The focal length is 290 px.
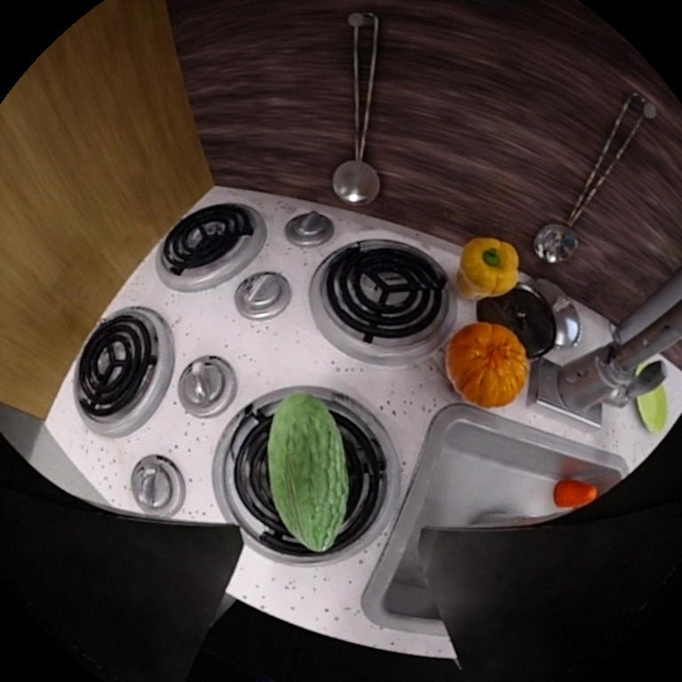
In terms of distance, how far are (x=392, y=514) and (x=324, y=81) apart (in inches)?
13.44

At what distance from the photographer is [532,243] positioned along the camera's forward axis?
232 mm

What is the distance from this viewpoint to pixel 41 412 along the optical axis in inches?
6.89

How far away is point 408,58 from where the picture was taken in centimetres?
13.5

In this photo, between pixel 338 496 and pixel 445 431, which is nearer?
pixel 338 496

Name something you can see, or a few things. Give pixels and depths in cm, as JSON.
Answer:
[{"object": "orange carrot", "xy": [575, 489], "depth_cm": 19.1}, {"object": "tap spout", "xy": [632, 352], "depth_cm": 12.2}, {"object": "kitchen utensil", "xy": [563, 243], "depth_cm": 20.6}, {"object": "green bitter melon", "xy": [297, 427], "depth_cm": 13.9}, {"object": "ladle", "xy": [350, 188], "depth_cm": 26.4}, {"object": "orange pumpkin", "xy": [476, 366], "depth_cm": 17.4}]

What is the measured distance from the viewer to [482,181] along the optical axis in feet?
0.675

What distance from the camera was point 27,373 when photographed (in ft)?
0.505

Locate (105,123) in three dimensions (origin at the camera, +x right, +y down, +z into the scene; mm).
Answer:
(-217, -200, 143)

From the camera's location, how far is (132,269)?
0.263 meters

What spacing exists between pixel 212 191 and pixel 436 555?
1.406 feet

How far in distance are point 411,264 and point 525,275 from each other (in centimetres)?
14.4

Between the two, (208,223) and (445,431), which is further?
(208,223)

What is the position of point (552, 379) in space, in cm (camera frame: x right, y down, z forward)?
(18.2, 3.3, 19.7)

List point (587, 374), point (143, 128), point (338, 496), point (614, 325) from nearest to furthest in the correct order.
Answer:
point (338, 496), point (587, 374), point (143, 128), point (614, 325)

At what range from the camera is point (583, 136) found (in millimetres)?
121

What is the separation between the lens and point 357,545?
150 millimetres

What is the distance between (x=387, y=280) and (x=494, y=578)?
0.781 ft
